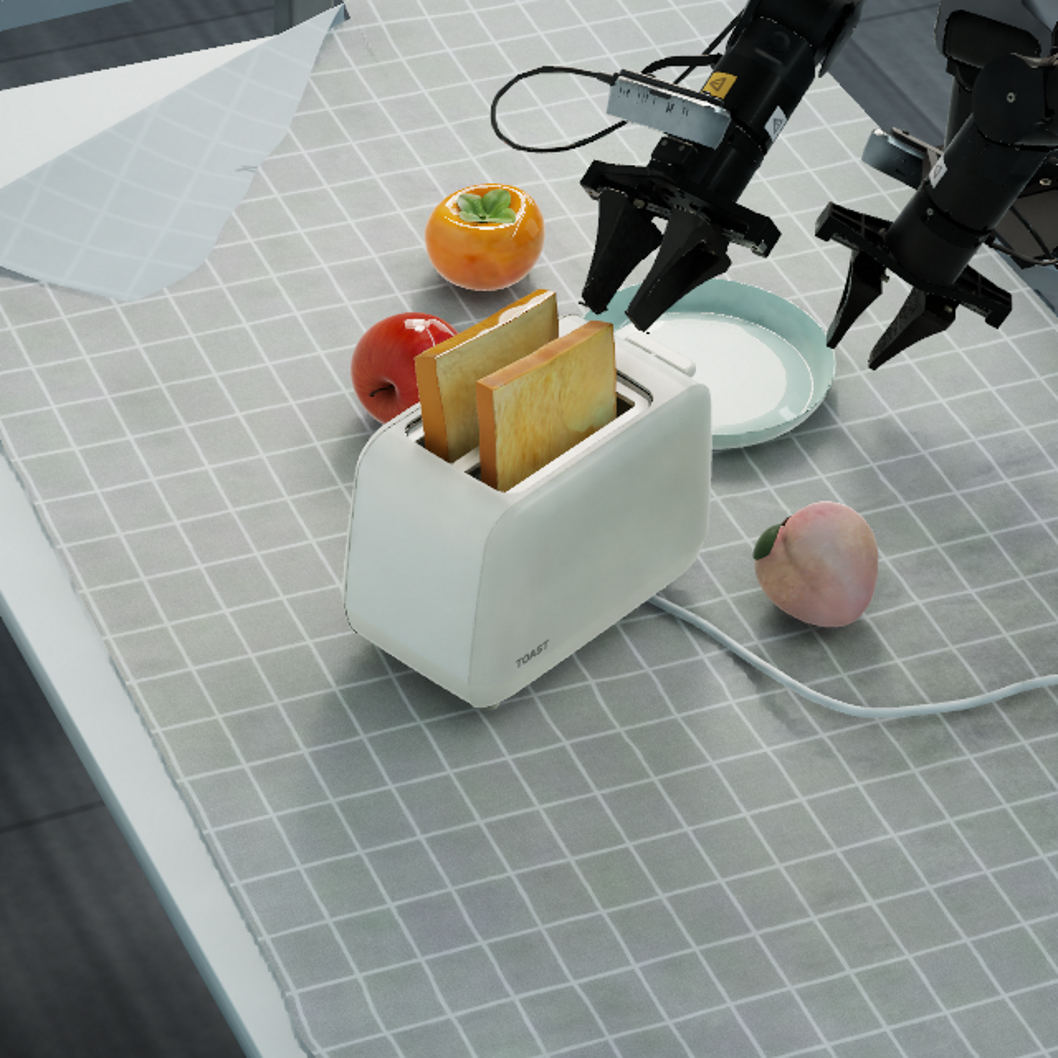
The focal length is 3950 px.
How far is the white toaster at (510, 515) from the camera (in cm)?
247.2
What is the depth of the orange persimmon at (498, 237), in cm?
279.8
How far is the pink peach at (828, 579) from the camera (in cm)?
252.5
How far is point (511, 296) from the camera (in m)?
2.82
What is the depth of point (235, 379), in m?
2.73
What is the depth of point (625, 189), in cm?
249.4
